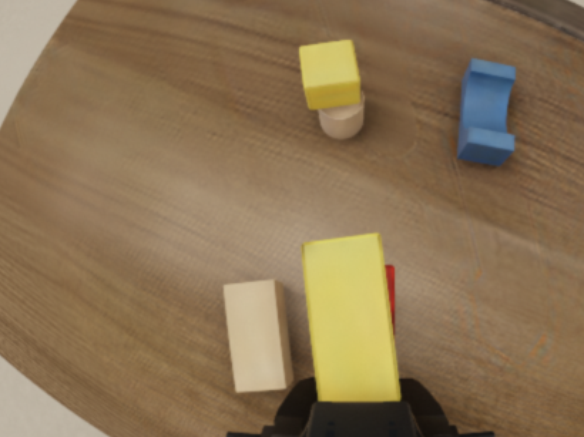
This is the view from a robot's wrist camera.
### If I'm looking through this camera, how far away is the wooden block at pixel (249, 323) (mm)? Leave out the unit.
233

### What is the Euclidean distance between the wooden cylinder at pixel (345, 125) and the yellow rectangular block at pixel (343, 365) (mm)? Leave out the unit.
157

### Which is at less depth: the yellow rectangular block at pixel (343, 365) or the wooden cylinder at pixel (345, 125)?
yellow rectangular block

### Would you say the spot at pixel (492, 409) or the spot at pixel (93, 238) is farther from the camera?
spot at pixel (93, 238)

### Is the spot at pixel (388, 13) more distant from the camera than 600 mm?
Nope.

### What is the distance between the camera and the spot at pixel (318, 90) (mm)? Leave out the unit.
228

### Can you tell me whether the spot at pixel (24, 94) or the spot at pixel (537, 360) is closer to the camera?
spot at pixel (537, 360)

